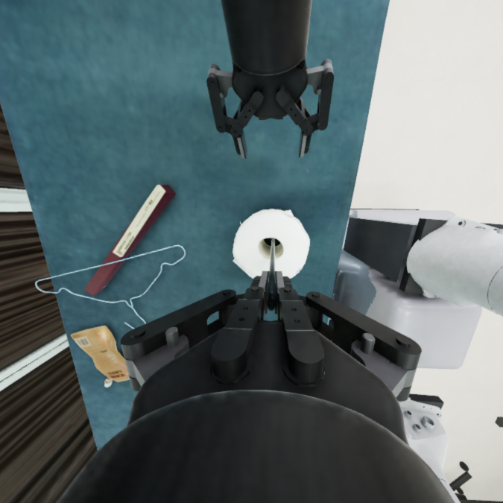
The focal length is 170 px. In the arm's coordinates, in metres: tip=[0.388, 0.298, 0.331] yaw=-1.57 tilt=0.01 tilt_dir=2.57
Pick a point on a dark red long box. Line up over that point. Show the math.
Dark red long box: pixel (160, 194)
Where the gripper would land: (274, 238)
Error right in the image ≈ -0.233 m
Error up in the image ≈ 0.090 m
Image right, in the arm's axes = (cos(yaw), sin(yaw)) = (cos(-1.57), sin(-1.57)) = (0.001, -1.000)
Image up, in the arm's axes = (-sin(yaw), cos(yaw)) = (1.000, 0.001)
Move = error right · image right + error up · image up = -0.233 · (0.001, -1.000) + 0.090 · (1.000, 0.001) = (0.090, 0.233) m
Goal = tip + move = (0.388, 0.298) + (0.090, 0.233) = (0.478, 0.531) m
Distance to move = √(0.090² + 0.233²) = 0.250 m
Already lined up (within 0.02 m)? 0.250 ≥ 0.02, so no
